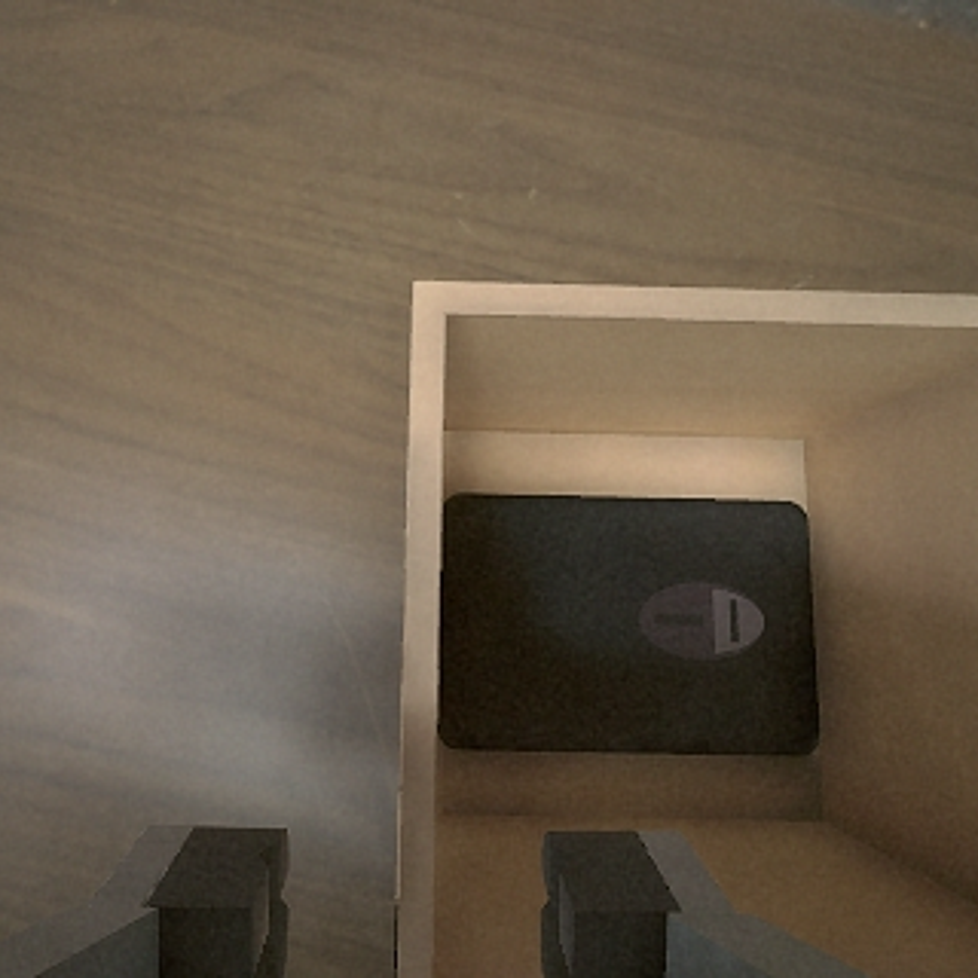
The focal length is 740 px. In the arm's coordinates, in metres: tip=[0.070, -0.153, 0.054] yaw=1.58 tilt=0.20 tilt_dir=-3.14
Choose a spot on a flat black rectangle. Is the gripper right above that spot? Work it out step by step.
Flat black rectangle: pixel (621, 652)
Going straight down, the gripper lands at: (417, 817)
Gap right in the image ~ 0.052 m
Gap up in the image ~ 0.019 m
Image right, in the arm's axes = (cos(yaw), sin(yaw)) = (cos(1.58), sin(1.58)) = (-0.009, 1.000)
Image up, in the arm's axes = (-sin(yaw), cos(yaw)) = (-1.000, -0.009)
Move = gap right * image right + gap up * image up = 0.052 * (-0.009, 1.000) + 0.019 * (-1.000, -0.009) = (-0.019, 0.052) m
New position = tip + move = (0.070, -0.153) + (-0.019, 0.052) = (0.051, -0.101) m
Length of the move = sqrt((-0.019)**2 + 0.052**2) = 0.055 m
Lined up (within 0.02 m)? 0.055 >= 0.02, so no
